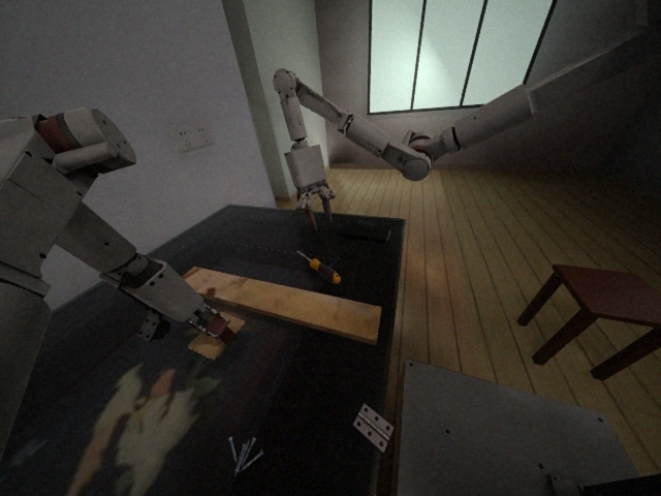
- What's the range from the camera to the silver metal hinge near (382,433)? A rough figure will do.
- About 29 centimetres.
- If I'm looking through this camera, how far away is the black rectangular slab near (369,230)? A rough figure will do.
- About 69 centimetres.
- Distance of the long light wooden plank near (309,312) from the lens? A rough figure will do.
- Estimated at 45 centimetres.
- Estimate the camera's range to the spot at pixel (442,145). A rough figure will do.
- It's 47 centimetres away.
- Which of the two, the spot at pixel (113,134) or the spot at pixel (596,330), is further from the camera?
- It would be the spot at pixel (596,330).
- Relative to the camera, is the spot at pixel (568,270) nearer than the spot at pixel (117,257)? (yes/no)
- No.
